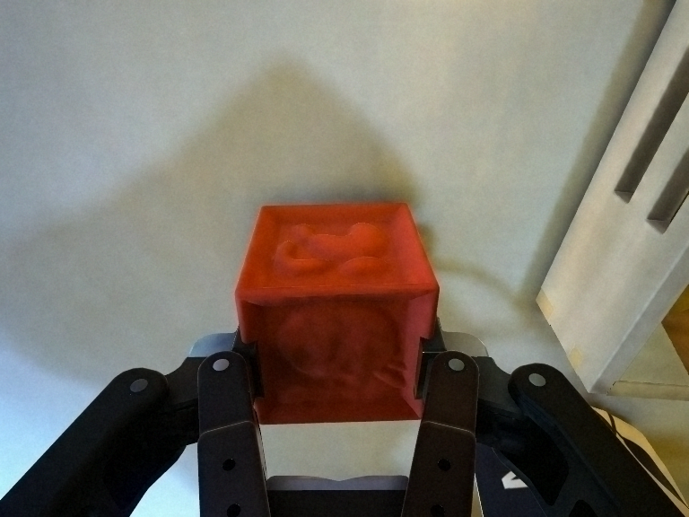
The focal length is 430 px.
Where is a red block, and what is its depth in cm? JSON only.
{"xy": [370, 280], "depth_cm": 12.1}
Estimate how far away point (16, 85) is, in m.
0.151
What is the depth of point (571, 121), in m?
0.157
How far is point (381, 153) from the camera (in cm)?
16.4
